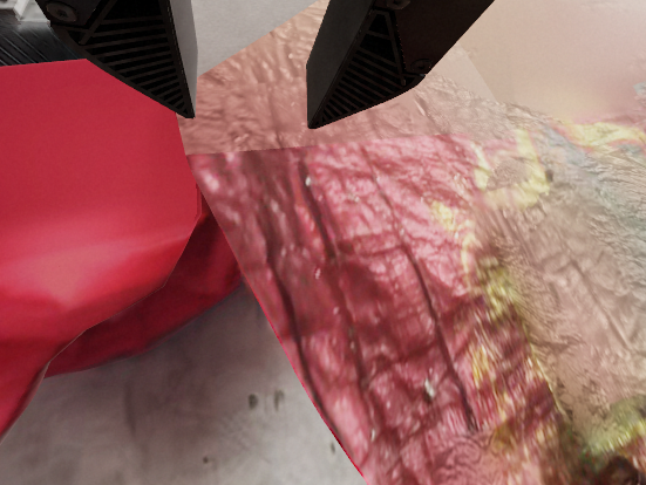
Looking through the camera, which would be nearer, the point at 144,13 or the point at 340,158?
the point at 144,13

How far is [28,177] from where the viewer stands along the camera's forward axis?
141 millimetres

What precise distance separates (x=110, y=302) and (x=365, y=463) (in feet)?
0.345

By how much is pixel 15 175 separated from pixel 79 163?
0.021 meters

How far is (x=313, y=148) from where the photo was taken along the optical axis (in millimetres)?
172

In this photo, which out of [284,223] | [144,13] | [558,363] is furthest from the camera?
[558,363]

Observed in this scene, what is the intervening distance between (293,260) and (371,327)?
0.118 ft

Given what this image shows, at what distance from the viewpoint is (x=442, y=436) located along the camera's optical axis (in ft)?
0.433

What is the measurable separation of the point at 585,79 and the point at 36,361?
42.2 centimetres

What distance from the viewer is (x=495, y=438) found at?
0.144 metres

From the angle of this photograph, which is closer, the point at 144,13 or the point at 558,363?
the point at 144,13

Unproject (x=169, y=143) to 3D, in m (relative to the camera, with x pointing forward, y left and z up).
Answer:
(0.161, 0.068, 0.046)

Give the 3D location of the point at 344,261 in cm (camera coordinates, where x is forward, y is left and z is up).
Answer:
(13.9, -0.9, -0.6)

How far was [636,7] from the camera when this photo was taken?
367 millimetres

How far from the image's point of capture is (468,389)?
14.3 cm

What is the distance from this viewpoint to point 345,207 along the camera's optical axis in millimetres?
156

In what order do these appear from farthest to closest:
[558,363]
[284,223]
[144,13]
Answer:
[558,363] > [284,223] > [144,13]

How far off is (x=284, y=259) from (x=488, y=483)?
111 mm

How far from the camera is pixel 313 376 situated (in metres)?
0.109

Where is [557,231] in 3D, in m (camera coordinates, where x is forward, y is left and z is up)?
(0.221, -0.151, 0.009)

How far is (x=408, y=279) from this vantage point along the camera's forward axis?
150mm

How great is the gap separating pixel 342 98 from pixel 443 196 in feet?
0.350
